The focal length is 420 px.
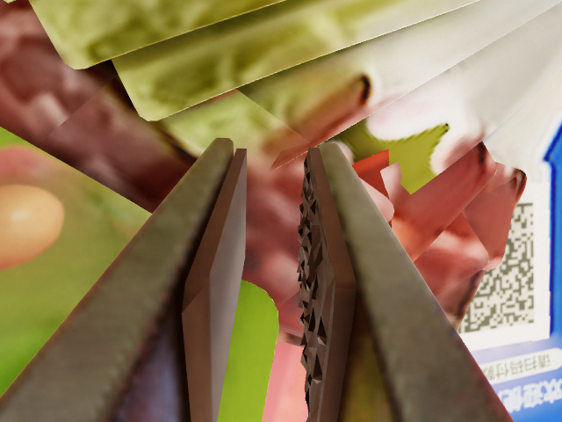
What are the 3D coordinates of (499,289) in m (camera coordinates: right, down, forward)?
(0.093, 0.033, 0.180)

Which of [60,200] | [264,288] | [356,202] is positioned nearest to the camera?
[356,202]

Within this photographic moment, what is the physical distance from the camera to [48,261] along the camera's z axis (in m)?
0.09

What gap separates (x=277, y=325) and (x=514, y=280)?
13.5 cm

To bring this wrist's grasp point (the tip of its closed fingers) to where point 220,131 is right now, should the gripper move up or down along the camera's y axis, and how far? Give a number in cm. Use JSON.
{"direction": "up", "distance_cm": 1.8}

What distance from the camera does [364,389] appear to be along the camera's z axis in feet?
0.11

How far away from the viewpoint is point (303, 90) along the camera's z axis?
0.355ft

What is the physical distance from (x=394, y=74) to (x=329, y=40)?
0.080 ft

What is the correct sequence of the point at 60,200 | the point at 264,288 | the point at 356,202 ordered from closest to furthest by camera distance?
the point at 356,202, the point at 60,200, the point at 264,288

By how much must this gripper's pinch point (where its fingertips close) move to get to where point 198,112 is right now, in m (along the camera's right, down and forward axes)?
(-0.018, -0.022, 0.013)

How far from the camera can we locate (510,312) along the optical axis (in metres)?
0.18

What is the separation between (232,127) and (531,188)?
0.451 feet

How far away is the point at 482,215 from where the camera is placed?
151 mm

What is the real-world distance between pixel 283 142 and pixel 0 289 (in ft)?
0.23

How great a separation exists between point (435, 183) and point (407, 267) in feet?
0.30

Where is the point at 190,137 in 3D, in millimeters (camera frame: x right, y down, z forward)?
(-22, -17, 99)

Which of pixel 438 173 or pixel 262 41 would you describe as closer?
pixel 262 41

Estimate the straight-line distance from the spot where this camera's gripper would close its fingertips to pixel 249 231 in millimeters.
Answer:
19

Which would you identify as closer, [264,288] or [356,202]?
[356,202]

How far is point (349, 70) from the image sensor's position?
0.11 meters

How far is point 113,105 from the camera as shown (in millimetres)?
97

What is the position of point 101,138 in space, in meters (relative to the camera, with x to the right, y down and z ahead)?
(-0.041, -0.017, 0.096)

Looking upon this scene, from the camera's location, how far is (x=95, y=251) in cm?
8.7

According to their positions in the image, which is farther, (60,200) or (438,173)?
(438,173)

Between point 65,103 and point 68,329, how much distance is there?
88 millimetres

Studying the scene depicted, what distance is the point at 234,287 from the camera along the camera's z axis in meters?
0.07

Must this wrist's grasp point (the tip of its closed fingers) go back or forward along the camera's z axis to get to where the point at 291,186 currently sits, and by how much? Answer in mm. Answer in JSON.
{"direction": "forward", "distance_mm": 19}
